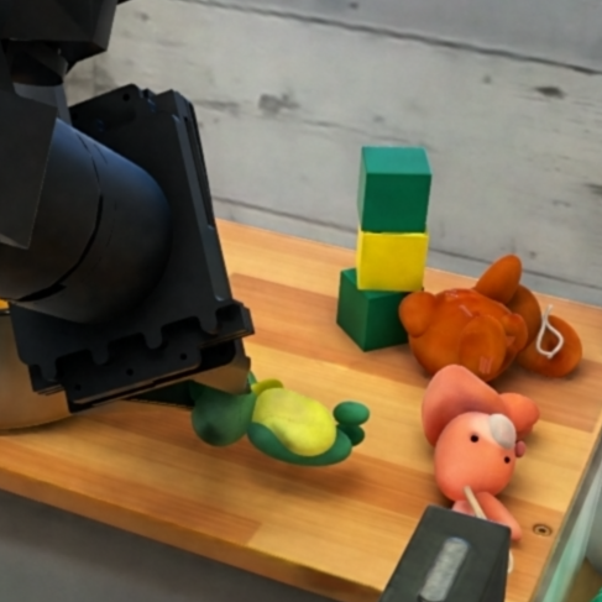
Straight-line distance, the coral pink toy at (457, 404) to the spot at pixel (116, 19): 30.7cm.
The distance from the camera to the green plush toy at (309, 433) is 49.7cm.
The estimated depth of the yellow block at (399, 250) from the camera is 60.3cm.
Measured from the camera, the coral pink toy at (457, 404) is 53.3cm away.
